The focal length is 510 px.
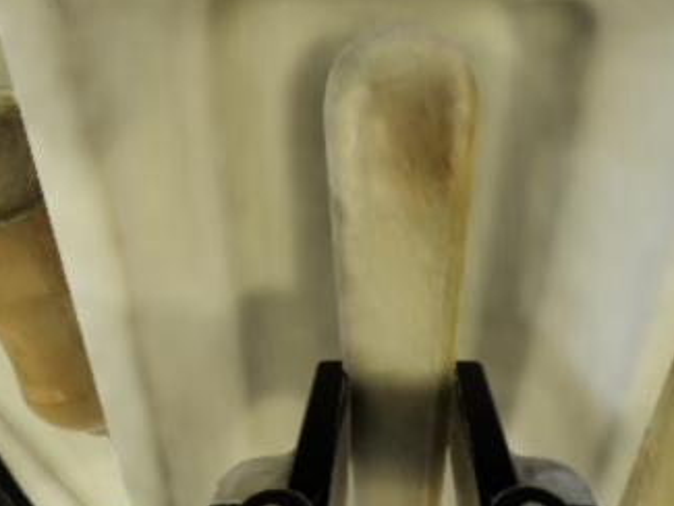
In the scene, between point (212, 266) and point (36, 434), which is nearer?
point (212, 266)

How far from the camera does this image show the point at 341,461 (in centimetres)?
8.8

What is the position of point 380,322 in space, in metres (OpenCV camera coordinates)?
(0.009, 0.014, 0.098)

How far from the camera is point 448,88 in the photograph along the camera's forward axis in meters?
0.083

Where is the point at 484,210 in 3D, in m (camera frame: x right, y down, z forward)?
(0.036, -0.010, 0.119)

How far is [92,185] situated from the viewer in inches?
3.05

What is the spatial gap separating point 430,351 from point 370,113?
0.153ft

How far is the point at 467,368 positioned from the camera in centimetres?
10.4

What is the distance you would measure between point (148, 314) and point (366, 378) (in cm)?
4.2

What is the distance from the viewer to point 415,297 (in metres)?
0.095

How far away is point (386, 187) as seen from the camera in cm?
8.9

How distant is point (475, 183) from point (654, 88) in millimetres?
44

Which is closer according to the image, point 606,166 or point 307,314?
point 606,166

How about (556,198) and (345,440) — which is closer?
(345,440)

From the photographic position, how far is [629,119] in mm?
85

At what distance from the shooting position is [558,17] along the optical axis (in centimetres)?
9.8

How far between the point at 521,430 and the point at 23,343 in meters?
0.122
